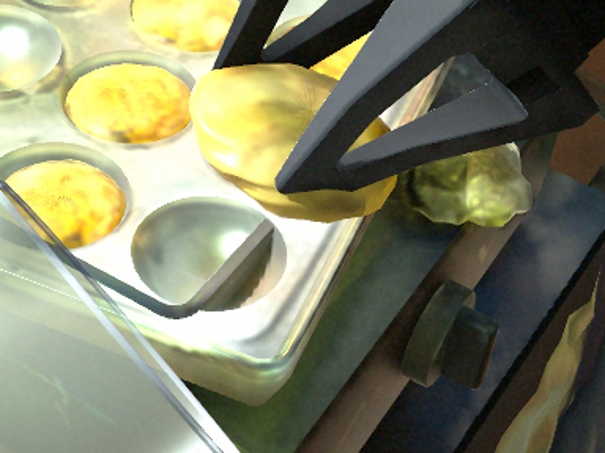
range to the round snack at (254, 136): 0.354 metres.
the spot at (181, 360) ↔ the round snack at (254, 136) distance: 0.199 metres.
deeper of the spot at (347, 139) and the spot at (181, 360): The spot at (181, 360).
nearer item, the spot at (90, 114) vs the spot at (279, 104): The spot at (279, 104).
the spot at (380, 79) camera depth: 0.323 metres.
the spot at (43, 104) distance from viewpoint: 0.622 metres.
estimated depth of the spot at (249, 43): 0.371 metres.
